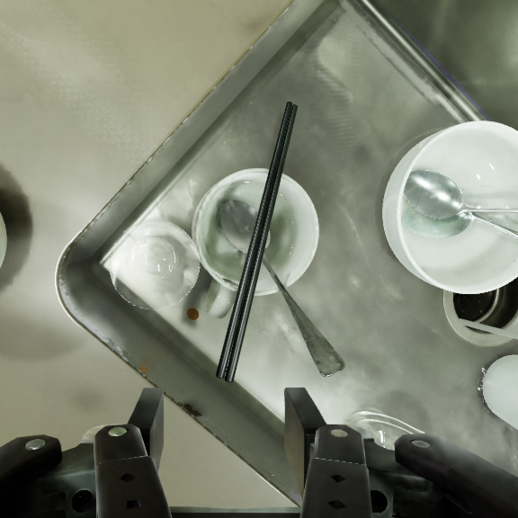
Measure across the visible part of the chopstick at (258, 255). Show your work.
True span ≈ 24.2 cm
Opposite edges: (228, 382), (295, 104)
Span in pixels = √((295 − 228)² + (382 − 104)²) = 286 px
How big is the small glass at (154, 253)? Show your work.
True span ≈ 7.6 cm
Opposite edges: (154, 219), (154, 309)
Span in pixels = 309 − 219 = 90 px
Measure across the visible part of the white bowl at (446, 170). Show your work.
True span ≈ 16.9 cm
Opposite edges: (432, 134), (507, 283)
Span in pixels = √((507 − 432)² + (283 − 134)²) = 167 px
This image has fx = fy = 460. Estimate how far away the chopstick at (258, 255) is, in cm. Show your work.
Distance = focal length × true span ÷ span in pixels = 460 × 24.2 ÷ 286 = 38.9 cm
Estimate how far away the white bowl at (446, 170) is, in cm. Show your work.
Distance = focal length × true span ÷ span in pixels = 460 × 16.9 ÷ 167 = 46.6 cm
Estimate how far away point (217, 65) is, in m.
0.279
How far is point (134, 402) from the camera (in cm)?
28.4
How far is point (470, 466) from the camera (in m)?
0.100
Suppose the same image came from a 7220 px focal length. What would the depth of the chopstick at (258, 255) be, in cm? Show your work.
Distance = focal length × true span ÷ span in pixels = 7220 × 24.2 ÷ 286 = 610.9 cm
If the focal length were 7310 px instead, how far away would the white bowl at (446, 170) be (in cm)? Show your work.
Distance = focal length × true span ÷ span in pixels = 7310 × 16.9 ÷ 167 = 739.8 cm
